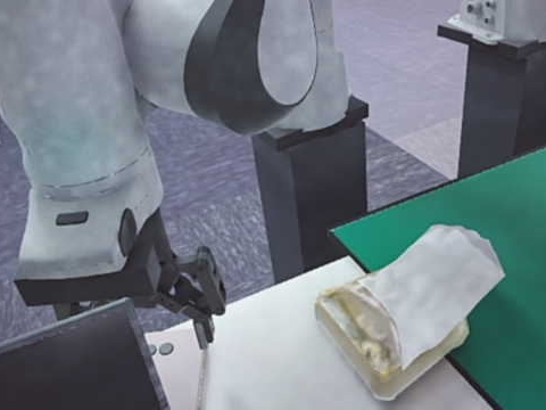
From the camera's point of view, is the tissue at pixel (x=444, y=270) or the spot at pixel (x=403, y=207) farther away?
The spot at pixel (x=403, y=207)
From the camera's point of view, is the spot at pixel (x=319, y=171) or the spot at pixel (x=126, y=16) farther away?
The spot at pixel (x=319, y=171)
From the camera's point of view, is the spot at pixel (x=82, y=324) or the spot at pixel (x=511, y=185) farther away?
The spot at pixel (x=511, y=185)
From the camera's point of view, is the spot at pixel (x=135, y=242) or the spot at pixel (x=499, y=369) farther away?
The spot at pixel (x=499, y=369)
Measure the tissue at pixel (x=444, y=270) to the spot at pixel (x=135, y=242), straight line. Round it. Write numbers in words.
Twelve inches
